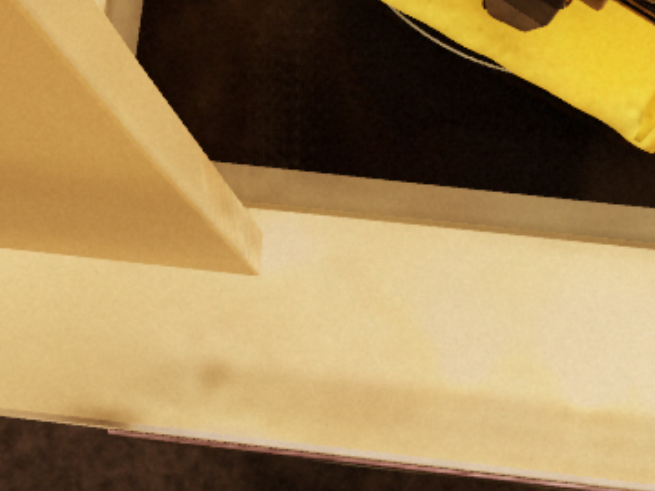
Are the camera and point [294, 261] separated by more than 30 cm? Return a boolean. true
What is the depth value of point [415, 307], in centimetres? 51.5 cm
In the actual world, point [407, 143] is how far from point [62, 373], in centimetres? 8.5 cm
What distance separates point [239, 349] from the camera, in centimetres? 51.6 cm
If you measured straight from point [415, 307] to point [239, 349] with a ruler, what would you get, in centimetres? 3.7 cm
